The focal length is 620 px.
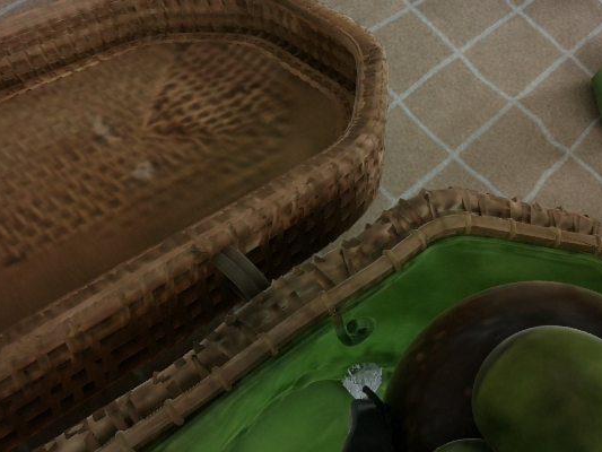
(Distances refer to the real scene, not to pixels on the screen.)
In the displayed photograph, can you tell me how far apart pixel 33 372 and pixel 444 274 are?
11.2 centimetres

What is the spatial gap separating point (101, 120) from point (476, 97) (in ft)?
0.63

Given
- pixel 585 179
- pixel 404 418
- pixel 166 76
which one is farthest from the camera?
pixel 585 179

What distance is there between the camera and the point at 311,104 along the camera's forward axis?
0.24 m

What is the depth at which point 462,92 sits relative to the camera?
0.33 m

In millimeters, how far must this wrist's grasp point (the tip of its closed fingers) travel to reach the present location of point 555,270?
61

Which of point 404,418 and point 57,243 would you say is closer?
point 404,418

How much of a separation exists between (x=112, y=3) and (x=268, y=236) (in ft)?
0.56

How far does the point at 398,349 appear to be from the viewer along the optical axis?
229mm

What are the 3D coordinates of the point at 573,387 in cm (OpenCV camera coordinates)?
(3.4, 2.0, 7.5)

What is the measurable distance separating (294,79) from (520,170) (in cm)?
13.2

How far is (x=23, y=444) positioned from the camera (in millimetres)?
238

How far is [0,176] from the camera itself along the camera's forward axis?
9.05 inches

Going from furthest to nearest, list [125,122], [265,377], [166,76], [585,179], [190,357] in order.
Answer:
[585,179], [166,76], [125,122], [265,377], [190,357]

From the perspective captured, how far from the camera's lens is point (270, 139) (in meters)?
0.23

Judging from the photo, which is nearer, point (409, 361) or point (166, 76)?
point (409, 361)

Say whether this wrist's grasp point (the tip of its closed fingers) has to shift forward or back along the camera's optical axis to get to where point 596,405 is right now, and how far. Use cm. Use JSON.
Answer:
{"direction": "back", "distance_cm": 4.4}

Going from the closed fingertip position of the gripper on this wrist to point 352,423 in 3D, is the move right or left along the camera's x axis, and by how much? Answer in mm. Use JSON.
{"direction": "left", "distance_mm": 37}

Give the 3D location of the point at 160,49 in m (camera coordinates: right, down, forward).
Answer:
(-0.064, -0.081, 0.285)

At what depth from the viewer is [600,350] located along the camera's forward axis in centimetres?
8.0

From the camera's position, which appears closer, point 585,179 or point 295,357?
point 295,357

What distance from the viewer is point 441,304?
20.5 cm

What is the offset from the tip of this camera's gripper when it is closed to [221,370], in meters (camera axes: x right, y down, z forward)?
(-0.062, -0.010, 0.015)

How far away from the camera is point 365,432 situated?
98 mm

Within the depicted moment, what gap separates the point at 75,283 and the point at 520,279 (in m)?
0.13

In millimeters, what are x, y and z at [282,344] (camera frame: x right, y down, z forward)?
(-4, 26, 137)
